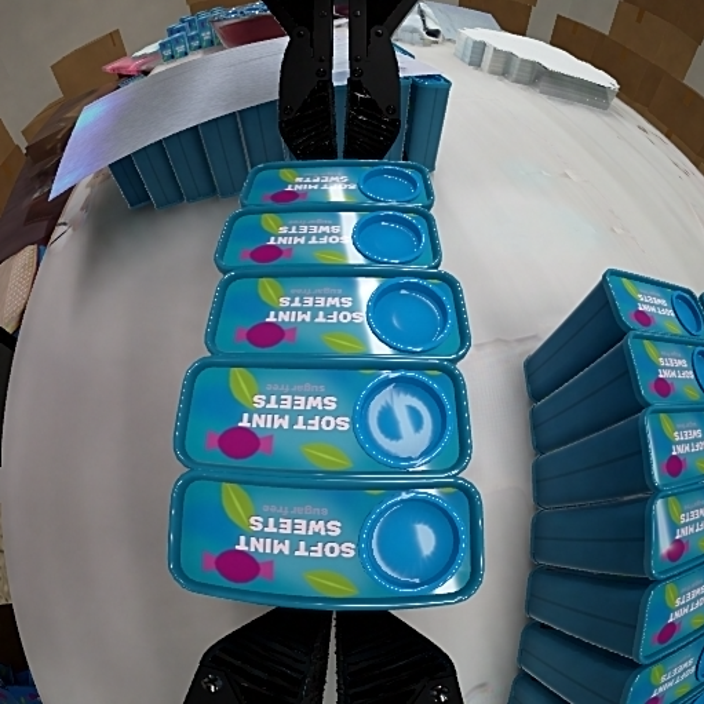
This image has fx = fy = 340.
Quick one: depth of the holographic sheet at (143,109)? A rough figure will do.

About 21 cm

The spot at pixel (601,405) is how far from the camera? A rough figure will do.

About 13 cm

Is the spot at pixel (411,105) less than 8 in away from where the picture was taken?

No

